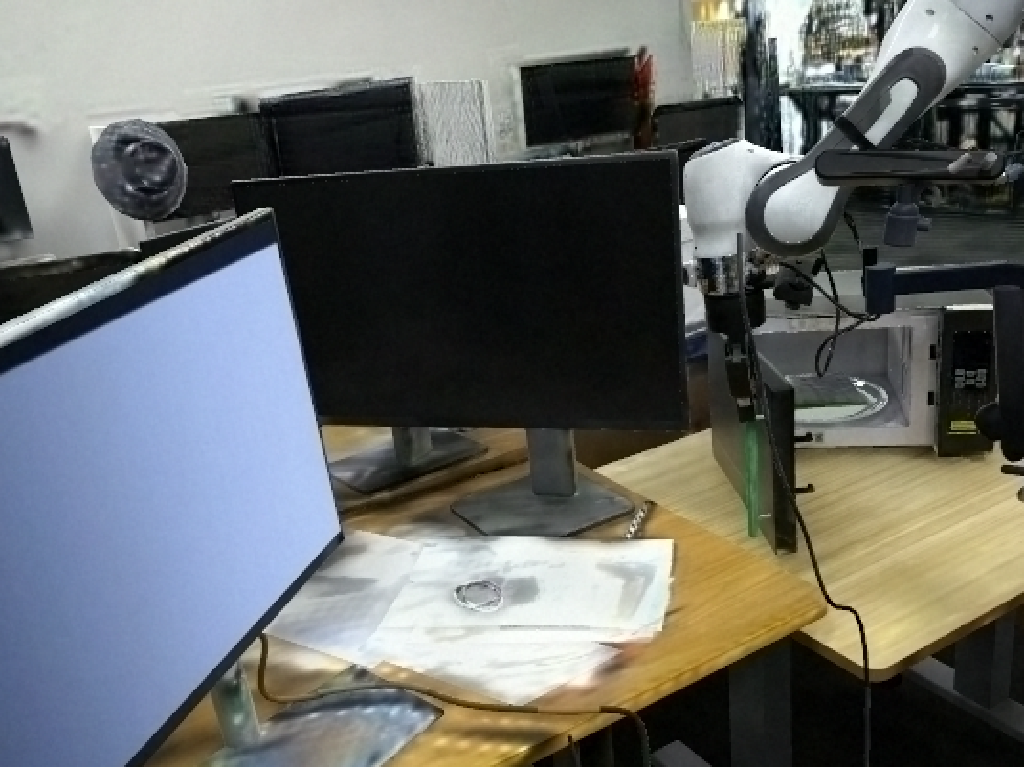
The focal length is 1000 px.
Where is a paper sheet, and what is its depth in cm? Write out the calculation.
Position in the image: (619, 597)
Edge pixels: (411, 580), (667, 584)
Span in the image = √((667 - 411)² + (584 - 580)²) = 256 px
Actual span ≈ 32.9 cm
Depth = focal length × actual span / span in the image = 1000 × 32.9 / 256 = 128.5 cm
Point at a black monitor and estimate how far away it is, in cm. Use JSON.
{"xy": [443, 257], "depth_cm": 129.9}
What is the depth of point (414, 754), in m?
0.987
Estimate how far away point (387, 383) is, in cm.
139.3
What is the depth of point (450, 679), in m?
1.093
